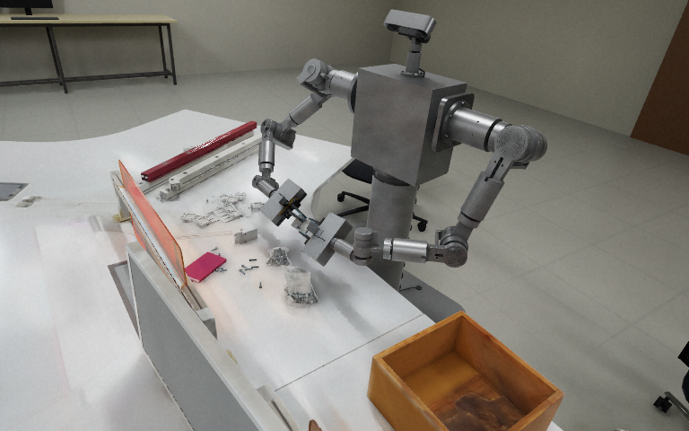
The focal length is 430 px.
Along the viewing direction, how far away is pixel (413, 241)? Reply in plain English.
Relative to the camera, pixel (413, 241) sits at a depth of 116 centimetres.
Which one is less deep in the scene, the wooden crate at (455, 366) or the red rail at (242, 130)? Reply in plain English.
Of the wooden crate at (455, 366) and the red rail at (242, 130), the lower depth value goes to the wooden crate.
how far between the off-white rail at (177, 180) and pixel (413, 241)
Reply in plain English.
Going straight from the off-white rail at (177, 180) to pixel (413, 241) covers 110 centimetres.
